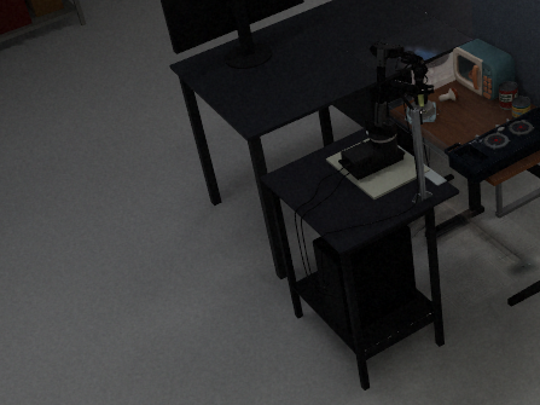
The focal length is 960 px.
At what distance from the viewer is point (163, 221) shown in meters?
4.388

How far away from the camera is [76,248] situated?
4.340m

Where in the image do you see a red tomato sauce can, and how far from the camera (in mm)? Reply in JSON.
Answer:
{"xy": [507, 94], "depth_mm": 3397}

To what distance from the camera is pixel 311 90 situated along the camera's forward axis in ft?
12.059

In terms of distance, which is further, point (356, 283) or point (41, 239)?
point (41, 239)

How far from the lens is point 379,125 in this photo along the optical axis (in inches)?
127.23

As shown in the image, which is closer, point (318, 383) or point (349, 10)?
point (318, 383)

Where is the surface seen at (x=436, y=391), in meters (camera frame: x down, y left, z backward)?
(0.664, -0.587, -3.348)

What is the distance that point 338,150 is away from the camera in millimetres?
3425

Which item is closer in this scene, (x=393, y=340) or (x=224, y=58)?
(x=393, y=340)

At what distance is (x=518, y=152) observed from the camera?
10.405ft

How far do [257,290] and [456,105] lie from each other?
1.105m

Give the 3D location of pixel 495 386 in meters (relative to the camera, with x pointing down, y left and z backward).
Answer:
(0.643, -0.790, -3.320)

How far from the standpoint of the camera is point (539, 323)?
3.514m

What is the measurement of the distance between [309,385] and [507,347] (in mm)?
734

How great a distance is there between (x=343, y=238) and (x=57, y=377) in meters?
1.373

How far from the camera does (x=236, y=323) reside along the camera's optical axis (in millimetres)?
3787

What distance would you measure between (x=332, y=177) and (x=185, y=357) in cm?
95.1

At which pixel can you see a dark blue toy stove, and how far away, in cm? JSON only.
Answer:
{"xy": [532, 132], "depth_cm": 323.8}
